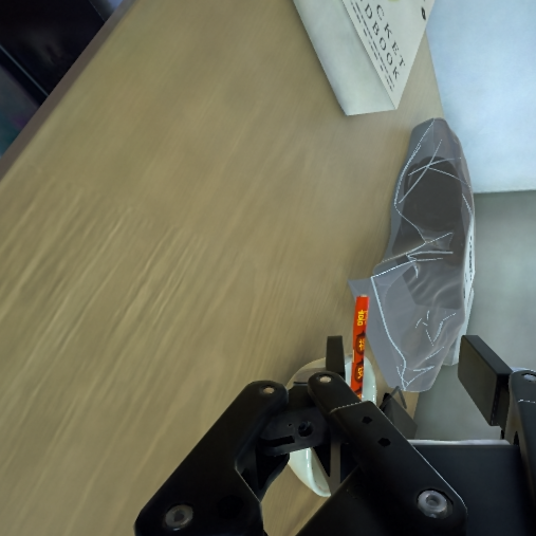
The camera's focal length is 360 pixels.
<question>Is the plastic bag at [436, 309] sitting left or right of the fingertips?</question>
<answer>right</answer>
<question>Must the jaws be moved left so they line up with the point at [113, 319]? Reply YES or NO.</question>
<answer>YES</answer>
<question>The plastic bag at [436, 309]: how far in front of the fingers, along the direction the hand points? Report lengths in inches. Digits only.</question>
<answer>12.9</answer>
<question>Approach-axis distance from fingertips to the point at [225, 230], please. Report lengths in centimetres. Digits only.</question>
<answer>12.2</answer>
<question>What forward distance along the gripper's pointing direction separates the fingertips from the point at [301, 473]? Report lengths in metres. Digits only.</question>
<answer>0.090</answer>
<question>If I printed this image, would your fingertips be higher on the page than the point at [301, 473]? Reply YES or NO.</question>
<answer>YES</answer>
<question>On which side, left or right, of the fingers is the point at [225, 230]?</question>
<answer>left</answer>
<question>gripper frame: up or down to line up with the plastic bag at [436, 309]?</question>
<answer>down</answer>
